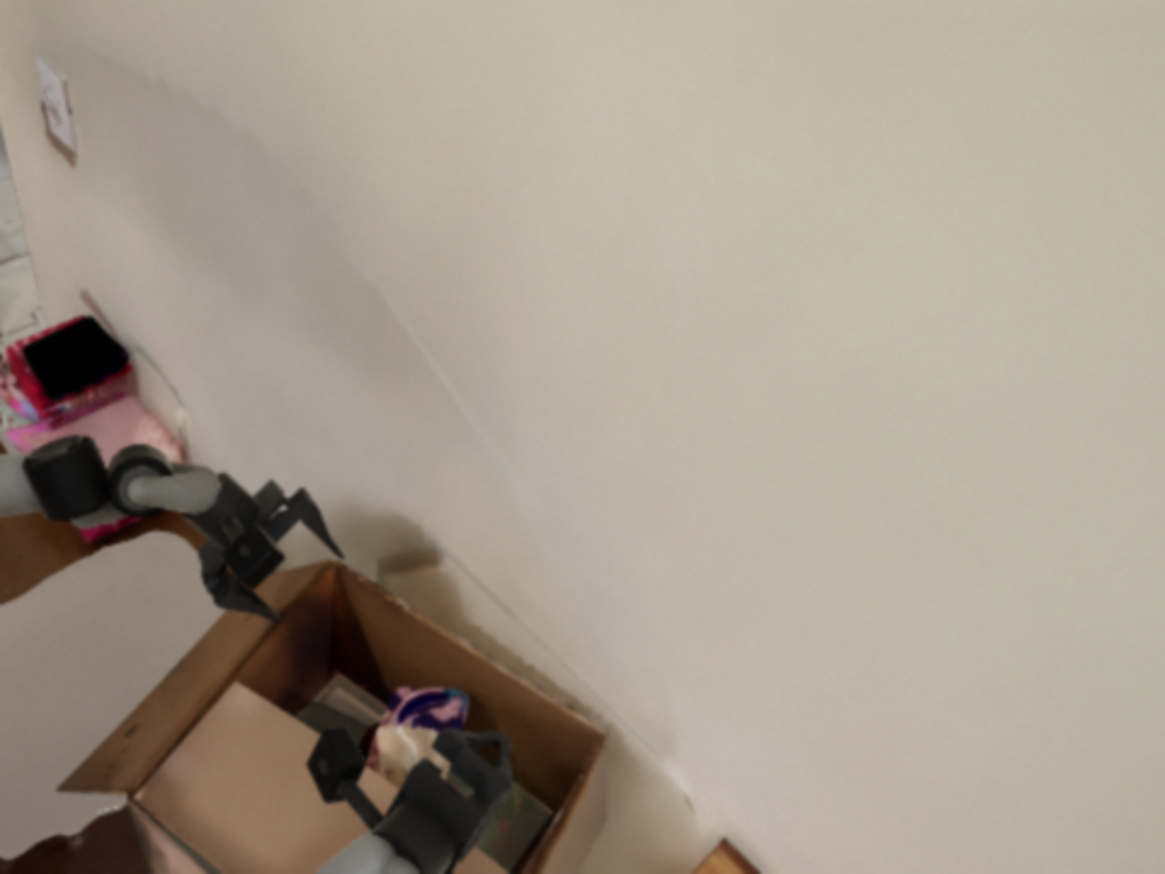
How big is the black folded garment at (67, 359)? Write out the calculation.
Actual size ≈ 13.2 cm
Opposite edges: (34, 376), (113, 338)
Apparent size = √((113 - 34)² + (376 - 338)²) = 88 px
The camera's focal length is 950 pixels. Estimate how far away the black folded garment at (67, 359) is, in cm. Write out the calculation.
Distance = focal length · actual size / apparent size = 950 · 13.2 / 88 = 142.5 cm
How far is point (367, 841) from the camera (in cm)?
67.1
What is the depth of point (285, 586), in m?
1.03
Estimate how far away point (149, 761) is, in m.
0.85
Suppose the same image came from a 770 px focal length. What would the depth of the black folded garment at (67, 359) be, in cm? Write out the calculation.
Distance = focal length · actual size / apparent size = 770 · 13.2 / 88 = 115.5 cm
